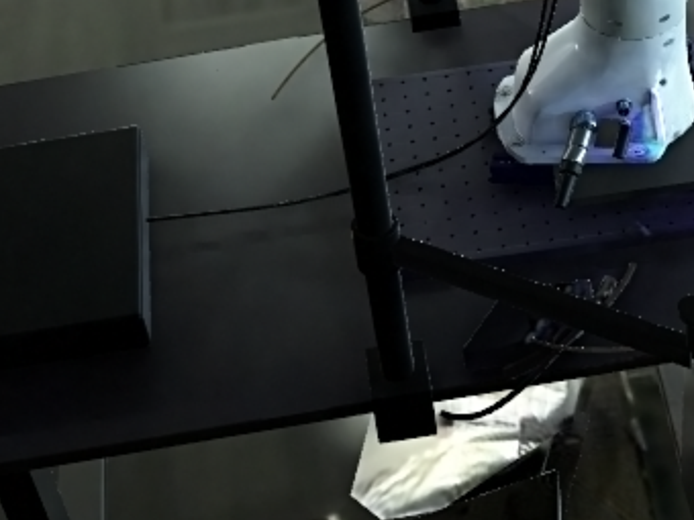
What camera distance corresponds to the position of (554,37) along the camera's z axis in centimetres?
192.7

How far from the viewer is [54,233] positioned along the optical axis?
6.382 ft

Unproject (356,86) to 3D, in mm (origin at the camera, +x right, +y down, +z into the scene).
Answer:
(8, -145, 1500)

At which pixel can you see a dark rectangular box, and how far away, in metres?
(76,253), 1.919 metres

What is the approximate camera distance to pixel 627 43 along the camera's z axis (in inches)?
72.48

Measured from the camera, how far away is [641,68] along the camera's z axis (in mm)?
1861

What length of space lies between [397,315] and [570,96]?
34.3cm

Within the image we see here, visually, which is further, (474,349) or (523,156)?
(523,156)

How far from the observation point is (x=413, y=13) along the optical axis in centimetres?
217.1

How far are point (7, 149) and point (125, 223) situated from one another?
202mm

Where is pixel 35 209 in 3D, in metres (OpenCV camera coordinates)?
(-0.340, -0.056, 1.976)

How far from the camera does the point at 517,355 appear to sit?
1792 mm

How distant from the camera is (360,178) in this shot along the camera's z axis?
5.172 feet

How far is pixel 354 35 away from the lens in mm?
1464

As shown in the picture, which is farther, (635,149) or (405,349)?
(635,149)

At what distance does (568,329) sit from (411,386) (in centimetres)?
17.1

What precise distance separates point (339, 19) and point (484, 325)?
463 mm
